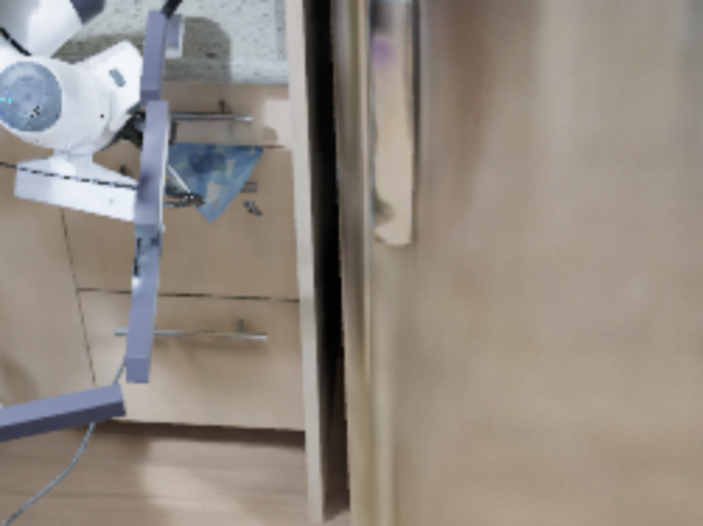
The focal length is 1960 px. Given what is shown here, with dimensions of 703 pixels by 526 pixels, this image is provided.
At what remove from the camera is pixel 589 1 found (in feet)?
6.132

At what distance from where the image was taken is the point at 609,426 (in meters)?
2.409

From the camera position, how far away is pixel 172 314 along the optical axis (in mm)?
2594

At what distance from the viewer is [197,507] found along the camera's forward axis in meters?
2.823

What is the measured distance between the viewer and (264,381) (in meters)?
2.699

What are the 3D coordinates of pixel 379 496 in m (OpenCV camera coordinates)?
(0.037, 0.307, 2.570)

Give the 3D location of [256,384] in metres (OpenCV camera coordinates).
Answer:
(-0.132, 0.169, 2.706)

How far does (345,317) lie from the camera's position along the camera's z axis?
7.494ft

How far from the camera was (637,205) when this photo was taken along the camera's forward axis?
2.090m

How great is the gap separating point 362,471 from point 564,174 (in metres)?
0.627

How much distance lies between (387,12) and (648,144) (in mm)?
354

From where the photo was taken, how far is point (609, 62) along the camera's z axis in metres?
1.930

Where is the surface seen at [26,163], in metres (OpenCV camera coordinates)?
(-0.344, -0.105, 2.058)

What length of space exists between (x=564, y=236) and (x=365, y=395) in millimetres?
387

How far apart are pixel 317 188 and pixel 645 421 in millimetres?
488

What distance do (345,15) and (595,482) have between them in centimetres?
85.6

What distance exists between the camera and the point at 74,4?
192.2 cm

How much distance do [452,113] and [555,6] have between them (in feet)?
0.587
